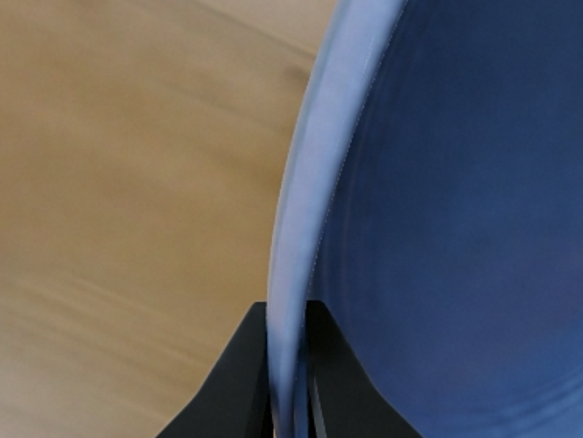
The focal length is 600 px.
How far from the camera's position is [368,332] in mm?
137

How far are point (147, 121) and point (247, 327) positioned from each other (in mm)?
222

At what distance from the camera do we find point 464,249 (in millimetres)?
141

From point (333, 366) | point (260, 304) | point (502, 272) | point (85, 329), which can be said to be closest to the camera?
point (333, 366)

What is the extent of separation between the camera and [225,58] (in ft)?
1.075

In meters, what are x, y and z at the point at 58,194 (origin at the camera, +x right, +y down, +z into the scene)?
(-0.102, -0.010, 0.268)

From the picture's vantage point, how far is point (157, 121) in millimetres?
298

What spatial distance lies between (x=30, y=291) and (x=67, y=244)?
25 millimetres

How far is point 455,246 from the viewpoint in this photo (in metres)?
0.138

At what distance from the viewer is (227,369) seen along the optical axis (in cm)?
8.0

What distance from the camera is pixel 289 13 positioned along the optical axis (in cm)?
35.5

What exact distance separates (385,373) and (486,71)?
76mm

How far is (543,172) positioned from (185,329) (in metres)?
0.162

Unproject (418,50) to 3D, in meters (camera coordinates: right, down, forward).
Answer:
(0.022, -0.029, 0.105)

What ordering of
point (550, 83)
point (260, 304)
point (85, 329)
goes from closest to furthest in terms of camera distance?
1. point (260, 304)
2. point (550, 83)
3. point (85, 329)

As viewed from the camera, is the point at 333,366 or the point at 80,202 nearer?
the point at 333,366

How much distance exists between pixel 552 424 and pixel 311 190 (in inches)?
7.27

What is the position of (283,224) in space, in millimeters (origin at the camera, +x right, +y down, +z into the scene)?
(-1, 1, 76)

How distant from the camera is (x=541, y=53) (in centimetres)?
12.0

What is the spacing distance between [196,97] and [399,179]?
0.693 feet

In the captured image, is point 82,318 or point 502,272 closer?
point 502,272

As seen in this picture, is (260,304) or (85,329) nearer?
(260,304)

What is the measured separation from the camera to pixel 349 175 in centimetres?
10.8
